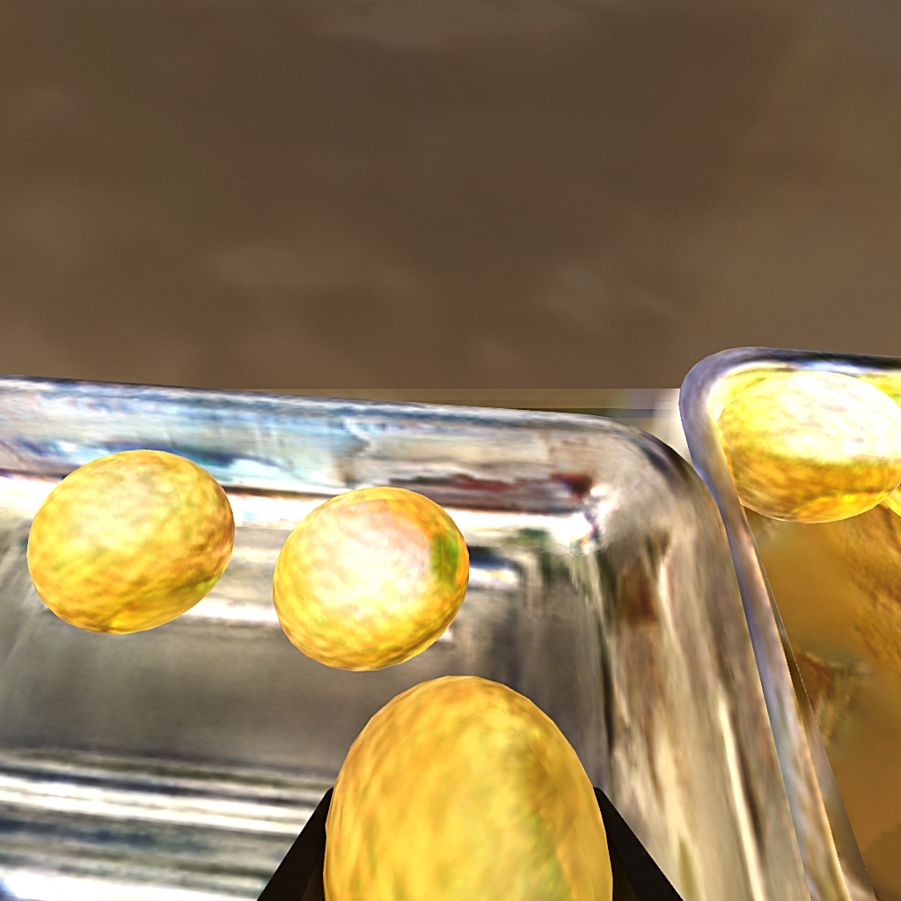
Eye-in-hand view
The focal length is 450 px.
[request] Under 3 cm from my fingertips to the round yellow food at x=368, y=549? Format: JSON
[reply] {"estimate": false}
